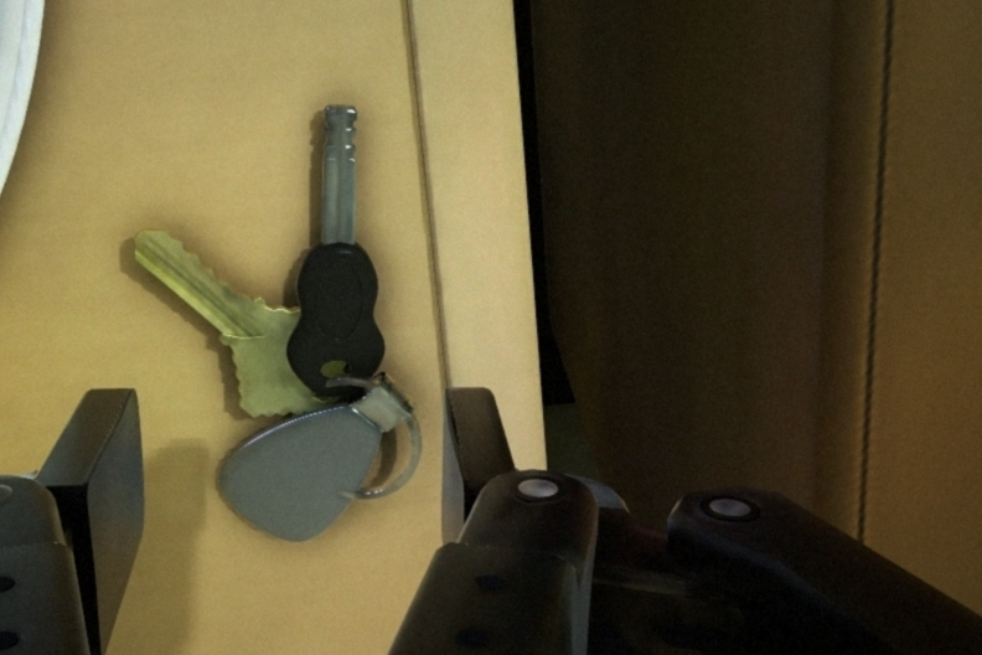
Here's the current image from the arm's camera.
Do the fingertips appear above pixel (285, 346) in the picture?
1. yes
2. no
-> 2
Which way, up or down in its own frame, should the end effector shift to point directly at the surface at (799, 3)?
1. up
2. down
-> 1
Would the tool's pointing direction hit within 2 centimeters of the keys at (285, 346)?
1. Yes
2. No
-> 1
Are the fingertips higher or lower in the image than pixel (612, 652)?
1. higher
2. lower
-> 1
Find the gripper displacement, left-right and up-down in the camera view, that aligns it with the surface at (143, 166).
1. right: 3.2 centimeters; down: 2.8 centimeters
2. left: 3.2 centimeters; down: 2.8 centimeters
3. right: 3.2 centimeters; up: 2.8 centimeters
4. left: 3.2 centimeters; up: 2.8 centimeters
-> 4
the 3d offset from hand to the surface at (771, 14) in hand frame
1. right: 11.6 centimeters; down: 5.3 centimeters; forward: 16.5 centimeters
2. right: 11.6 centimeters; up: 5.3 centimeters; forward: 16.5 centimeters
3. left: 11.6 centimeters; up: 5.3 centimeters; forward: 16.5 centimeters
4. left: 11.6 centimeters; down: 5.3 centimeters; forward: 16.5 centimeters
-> 2
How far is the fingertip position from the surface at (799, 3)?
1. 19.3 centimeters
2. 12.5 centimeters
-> 1
